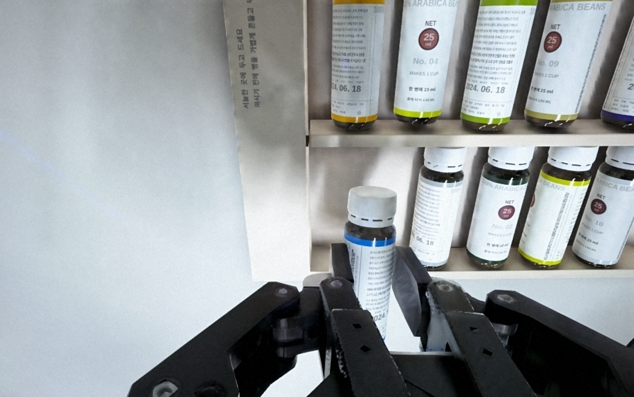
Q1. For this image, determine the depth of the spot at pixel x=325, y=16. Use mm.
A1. 183 millimetres

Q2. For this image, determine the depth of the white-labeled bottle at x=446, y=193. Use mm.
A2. 199 millimetres

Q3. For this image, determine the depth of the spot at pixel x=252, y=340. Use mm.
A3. 100 millimetres

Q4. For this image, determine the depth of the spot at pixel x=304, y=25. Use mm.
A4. 166 millimetres

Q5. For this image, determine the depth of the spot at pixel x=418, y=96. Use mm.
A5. 176 millimetres

